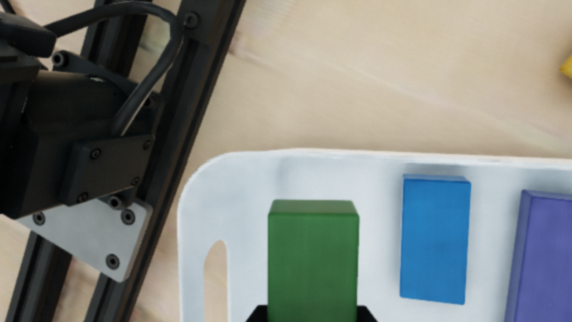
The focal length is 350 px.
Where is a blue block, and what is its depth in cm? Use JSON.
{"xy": [421, 233], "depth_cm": 16.8}
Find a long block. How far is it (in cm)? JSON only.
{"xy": [561, 272], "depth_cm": 15.5}
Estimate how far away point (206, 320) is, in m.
0.221
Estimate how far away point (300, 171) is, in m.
0.195
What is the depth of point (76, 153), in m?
0.132
